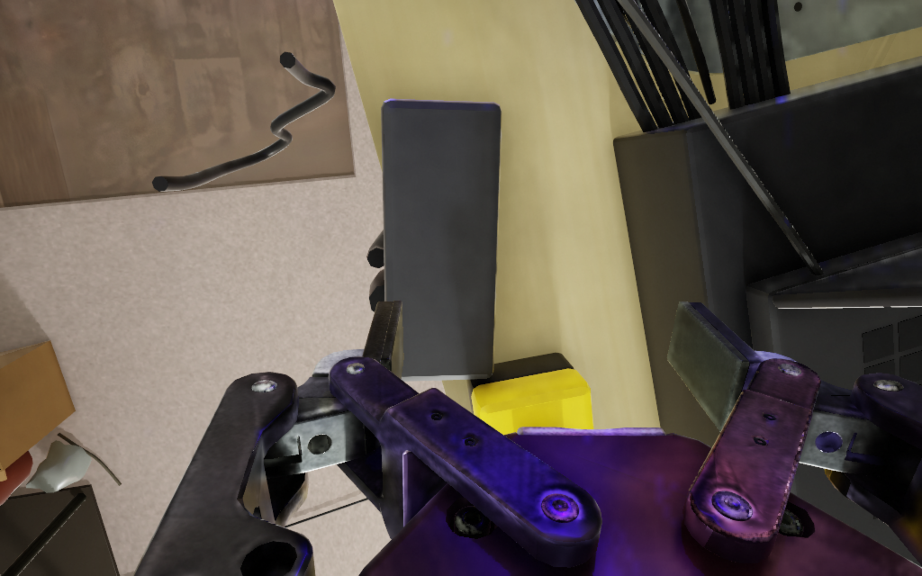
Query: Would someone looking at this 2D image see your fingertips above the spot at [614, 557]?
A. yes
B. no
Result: A.
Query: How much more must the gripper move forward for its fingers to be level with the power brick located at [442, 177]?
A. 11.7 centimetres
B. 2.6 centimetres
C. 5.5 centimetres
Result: A.
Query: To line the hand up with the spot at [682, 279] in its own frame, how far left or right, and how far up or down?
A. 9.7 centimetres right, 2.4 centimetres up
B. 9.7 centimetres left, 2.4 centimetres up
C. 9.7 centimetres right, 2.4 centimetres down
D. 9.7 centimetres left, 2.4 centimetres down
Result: C.
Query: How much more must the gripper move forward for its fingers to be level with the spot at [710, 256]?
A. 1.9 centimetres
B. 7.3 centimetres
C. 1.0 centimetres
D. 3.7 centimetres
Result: B.
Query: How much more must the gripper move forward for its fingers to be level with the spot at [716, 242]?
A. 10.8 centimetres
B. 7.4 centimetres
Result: B.
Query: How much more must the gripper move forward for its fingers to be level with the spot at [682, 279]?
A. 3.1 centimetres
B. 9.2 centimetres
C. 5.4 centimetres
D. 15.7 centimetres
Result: B.
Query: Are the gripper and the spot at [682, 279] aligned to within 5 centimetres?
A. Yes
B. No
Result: B.
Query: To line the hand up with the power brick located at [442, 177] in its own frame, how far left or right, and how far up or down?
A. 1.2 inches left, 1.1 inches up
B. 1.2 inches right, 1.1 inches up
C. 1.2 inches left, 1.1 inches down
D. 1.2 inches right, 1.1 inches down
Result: A.
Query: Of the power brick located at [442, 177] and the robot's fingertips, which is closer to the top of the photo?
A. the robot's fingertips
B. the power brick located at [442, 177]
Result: B.
